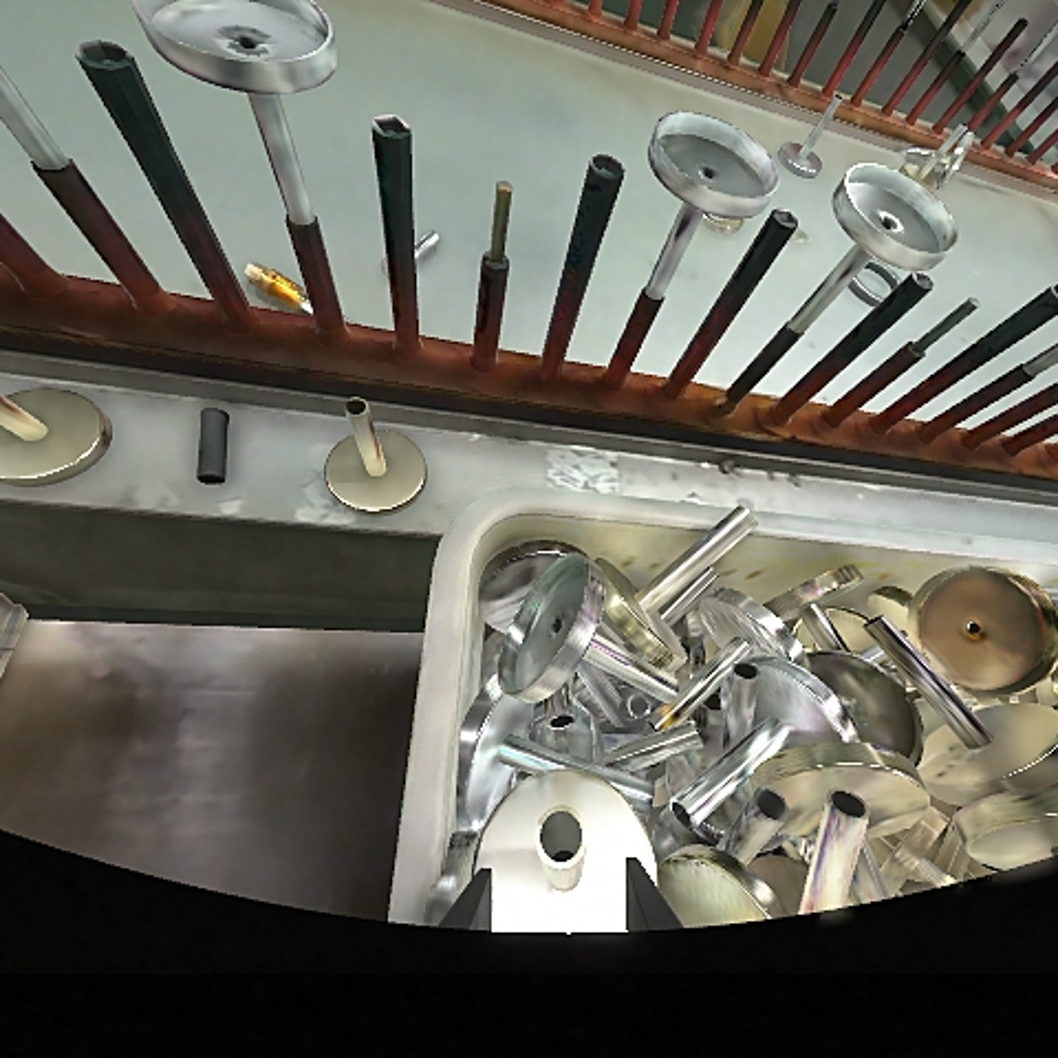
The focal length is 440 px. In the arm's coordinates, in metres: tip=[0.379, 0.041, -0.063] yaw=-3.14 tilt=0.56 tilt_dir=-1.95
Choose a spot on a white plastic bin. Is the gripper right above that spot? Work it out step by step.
White plastic bin: at (433, 783)
Going straight down, the gripper lands at: (553, 876)
Offset right in the picture ≈ -0.034 m
Offset up in the picture ≈ 0.018 m
Picture right, in the arm's axes = (cos(yaw), sin(yaw)) = (cos(-3.14), sin(-3.14)) = (-1.000, -0.002)
Picture up, in the arm's axes = (-sin(yaw), cos(yaw)) = (0.002, -1.000)
Move = offset right * picture right + offset up * picture up = -0.034 * (-1.000, -0.002) + 0.018 * (0.002, -1.000) = (0.034, -0.018) m
Target = tip + move = (0.379, 0.041) + (0.034, -0.018) = (0.413, 0.023) m
Distance to move = sqrt(0.034^2 + (-0.018)^2) = 0.038 m
Lined up (within 0.02 m)? 0.038 >= 0.02, so no
